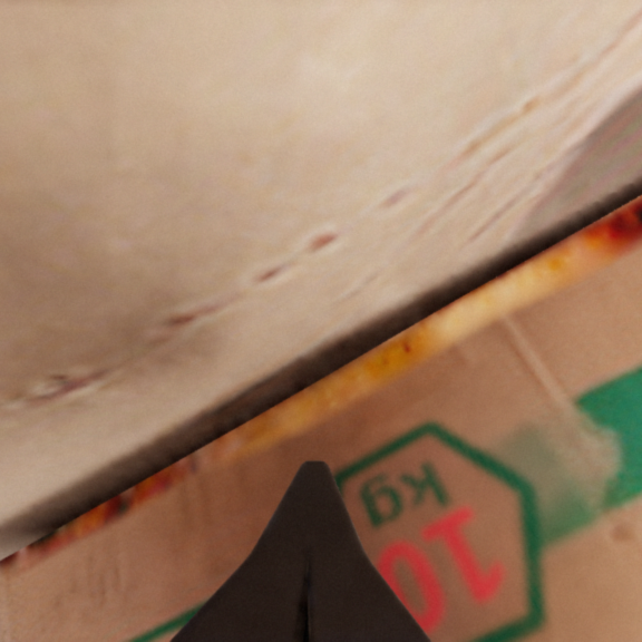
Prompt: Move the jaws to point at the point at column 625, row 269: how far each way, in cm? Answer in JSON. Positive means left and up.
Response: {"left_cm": -7.7, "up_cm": 2.4}

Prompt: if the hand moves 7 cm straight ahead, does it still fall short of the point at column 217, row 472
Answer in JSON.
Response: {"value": false}

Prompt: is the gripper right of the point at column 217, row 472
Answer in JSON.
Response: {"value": true}

